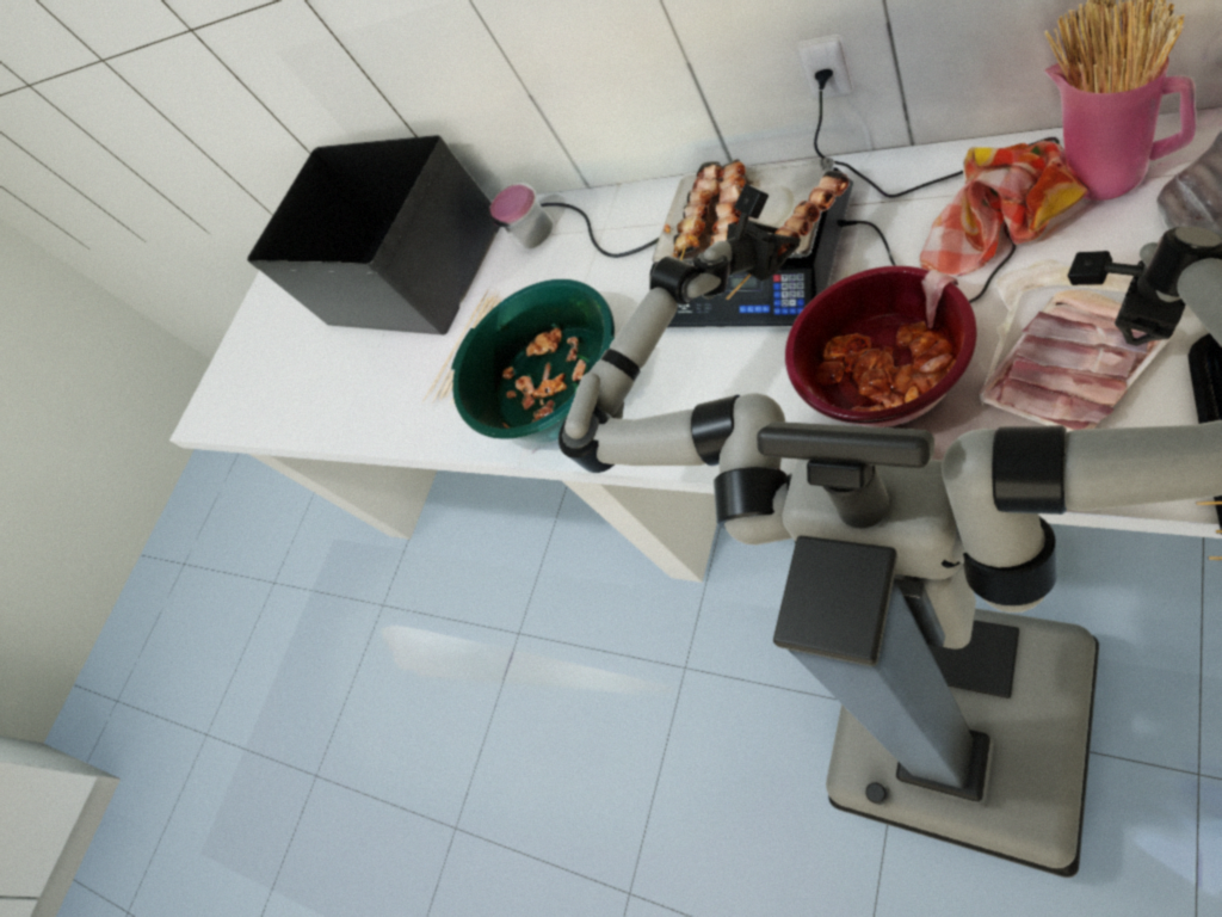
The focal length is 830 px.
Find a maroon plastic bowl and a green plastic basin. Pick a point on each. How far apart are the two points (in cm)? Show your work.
Maroon plastic bowl: at (874, 312), depth ≈ 141.6 cm
Green plastic basin: at (489, 417), depth ≈ 168.3 cm
Difference across the image ≈ 71.4 cm
Depth difference = 168.3 - 141.6 = 26.7 cm
Total distance = √(difference across the image² + depth difference²) = √(71.4² + 26.7²) = 76.2 cm
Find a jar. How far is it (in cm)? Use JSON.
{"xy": [531, 227], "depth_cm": 188.8}
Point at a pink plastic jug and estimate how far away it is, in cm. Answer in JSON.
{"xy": [1098, 157], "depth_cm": 127.0}
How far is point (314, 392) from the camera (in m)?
2.061
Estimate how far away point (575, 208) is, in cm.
192.3
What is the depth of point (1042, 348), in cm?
125.2
